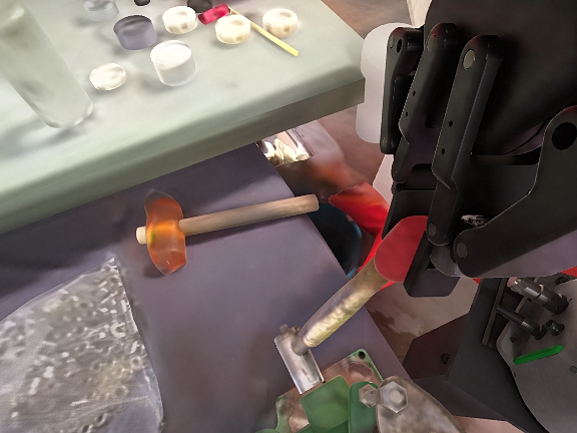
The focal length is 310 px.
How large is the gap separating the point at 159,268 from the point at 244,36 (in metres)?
0.404

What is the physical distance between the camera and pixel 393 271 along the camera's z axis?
151 mm

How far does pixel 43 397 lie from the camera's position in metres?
0.389

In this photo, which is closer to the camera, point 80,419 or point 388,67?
point 388,67

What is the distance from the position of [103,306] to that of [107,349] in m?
0.067

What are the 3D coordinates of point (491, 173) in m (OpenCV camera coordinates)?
(0.066, -0.014, 0.101)

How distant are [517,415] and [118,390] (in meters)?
0.518

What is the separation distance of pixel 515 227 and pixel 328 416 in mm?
223

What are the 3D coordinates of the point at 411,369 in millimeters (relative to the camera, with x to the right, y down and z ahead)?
(305, 380, 768)

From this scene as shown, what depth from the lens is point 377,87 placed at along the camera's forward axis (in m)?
0.465

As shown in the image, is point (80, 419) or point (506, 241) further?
point (80, 419)

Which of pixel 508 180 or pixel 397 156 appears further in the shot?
pixel 397 156

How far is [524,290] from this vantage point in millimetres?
405

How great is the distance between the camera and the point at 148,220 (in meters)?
0.495

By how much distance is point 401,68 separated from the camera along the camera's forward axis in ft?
0.479

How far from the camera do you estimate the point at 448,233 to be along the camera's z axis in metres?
0.111

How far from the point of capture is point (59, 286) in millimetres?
481
